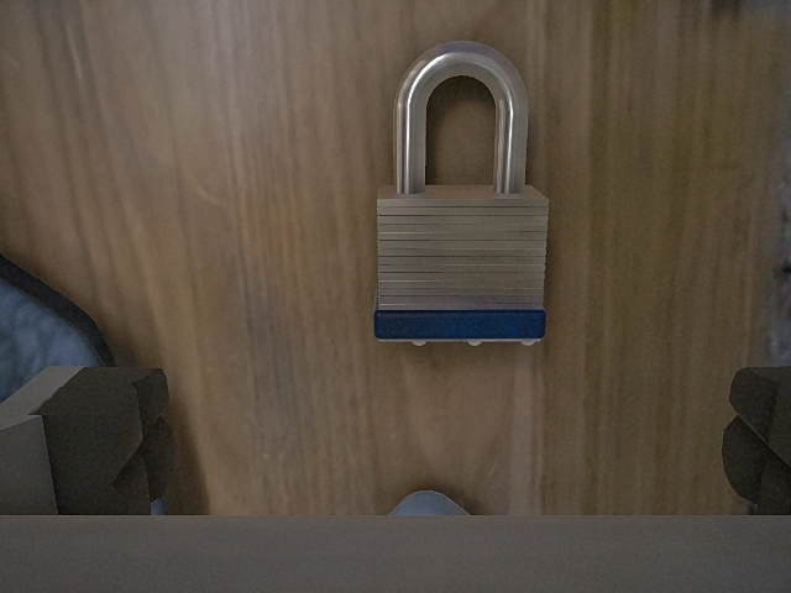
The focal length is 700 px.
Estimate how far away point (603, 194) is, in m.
0.192
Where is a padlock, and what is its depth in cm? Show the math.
Location: (469, 264)
Endpoints: (459, 341), (465, 40)
Span in the image = √((465 − 459)² + (341 − 40)²) = 301 px
True span ≈ 7.3 cm
Distance from the camera = focal length × true span ÷ span in the image = 700 × 7.3 ÷ 301 = 17.0 cm
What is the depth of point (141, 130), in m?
0.187
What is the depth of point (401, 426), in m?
0.213
